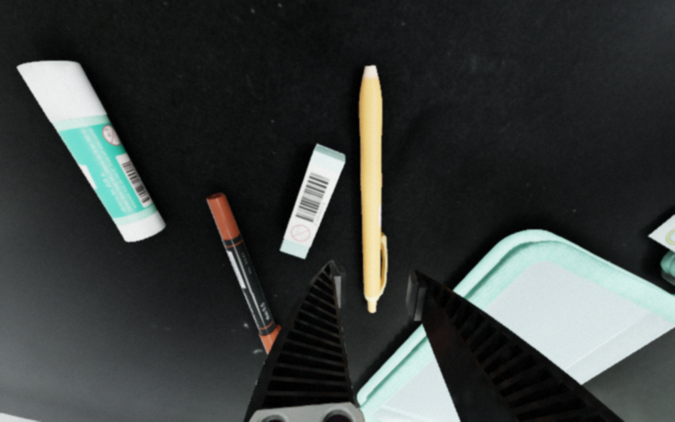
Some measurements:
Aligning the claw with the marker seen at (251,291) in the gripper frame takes 6.2 cm left and 4.3 cm down.
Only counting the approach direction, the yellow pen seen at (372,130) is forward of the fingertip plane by 3.6 cm.
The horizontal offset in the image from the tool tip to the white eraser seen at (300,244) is 2.9 cm left.
